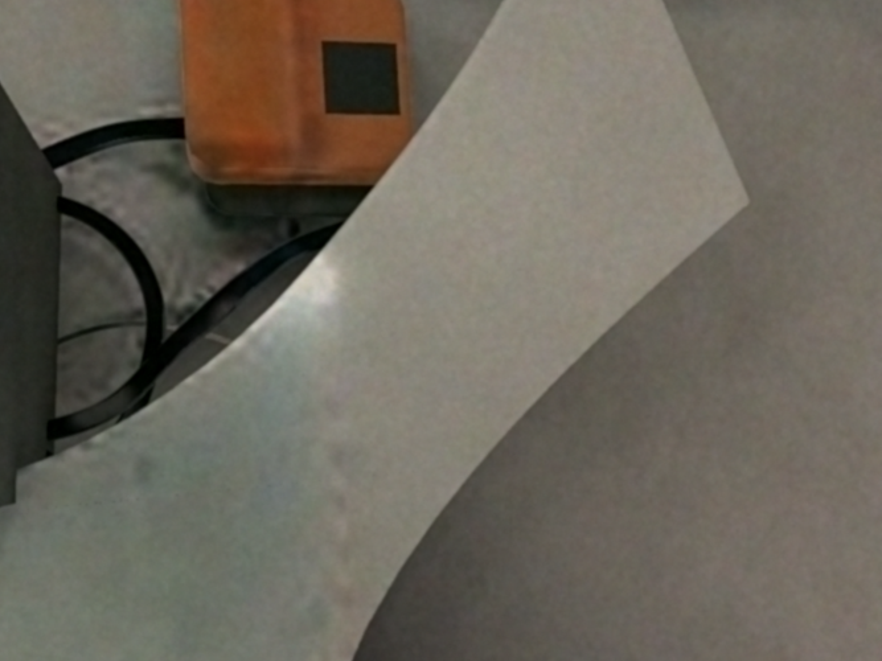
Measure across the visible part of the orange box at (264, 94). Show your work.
Physical size ~ 9.9 cm
Endpoints: (184, 94), (409, 94)
Apparent size = 409 - 184 = 225 px
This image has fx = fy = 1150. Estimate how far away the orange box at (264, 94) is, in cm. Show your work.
Distance from the camera = focal length * physical size / apparent size = 1150 * 9.9 / 225 = 50.6 cm
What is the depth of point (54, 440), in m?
0.515
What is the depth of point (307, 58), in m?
0.520
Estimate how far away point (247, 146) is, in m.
0.509
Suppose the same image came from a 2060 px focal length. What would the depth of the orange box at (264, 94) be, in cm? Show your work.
Distance from the camera = focal length * physical size / apparent size = 2060 * 9.9 / 225 = 90.6 cm
